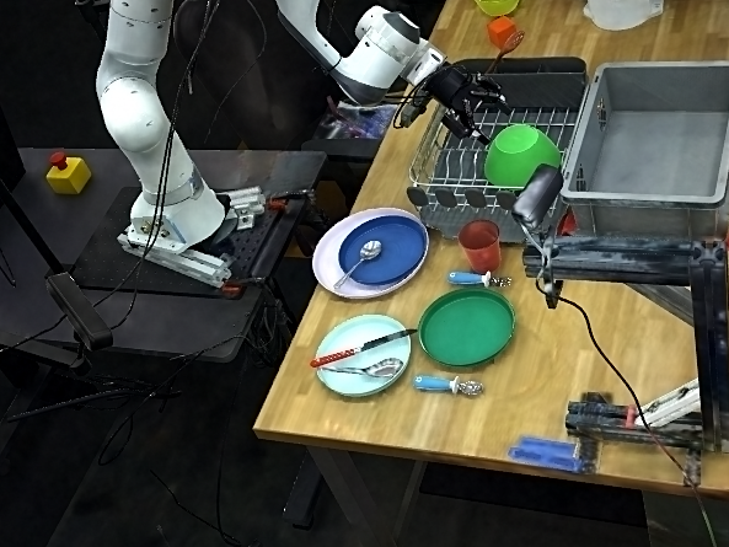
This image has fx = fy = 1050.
In this image, the depth of the blue handled utensil seen at (440,385) is roughly 1.87 metres.
The green plate seen at (457,330) is at a depth of 1.96 metres.
The distance separating the blue handled utensil seen at (440,385) and the spot at pixel (542,80) is roughly 0.71 metres.
The red plastic cup seen at (483,242) lies at roughly 2.06 metres from the camera.
The dark blue plate seen at (411,246) appears at a camera distance of 2.14 metres.
From the lens, the spot at pixel (542,80) is about 2.17 metres away.
From the viewpoint of this photo, the spot at pixel (456,157) is 2.25 metres away.
The red plastic cup seen at (483,242) lies at a distance from the dark blue plate seen at (411,246) of about 0.16 metres.
